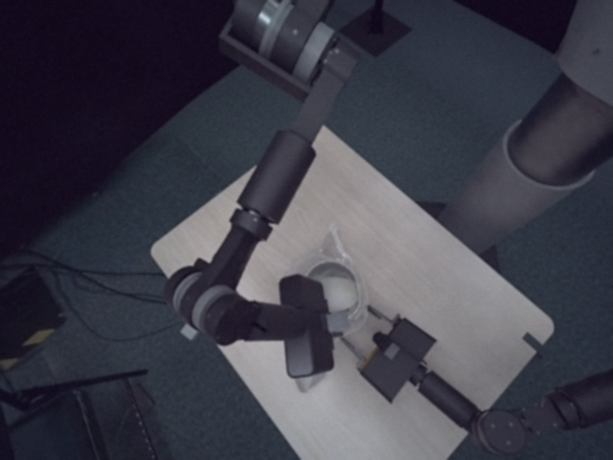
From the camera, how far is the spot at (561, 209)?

Estimated at 4.9 feet.

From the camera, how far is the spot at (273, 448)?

Its depth is about 4.0 feet.

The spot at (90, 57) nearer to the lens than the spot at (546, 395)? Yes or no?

No

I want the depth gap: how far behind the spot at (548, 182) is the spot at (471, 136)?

Estimated 3.4 feet.

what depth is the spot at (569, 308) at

4.4 feet from the camera.

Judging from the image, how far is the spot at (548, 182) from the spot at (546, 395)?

1.3 feet

